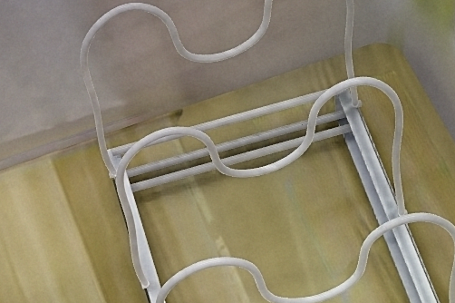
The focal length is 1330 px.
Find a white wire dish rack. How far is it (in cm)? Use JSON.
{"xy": [353, 122], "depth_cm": 92.1}
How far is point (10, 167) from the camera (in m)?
0.97
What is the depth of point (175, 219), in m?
0.94
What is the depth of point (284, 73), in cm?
99.3
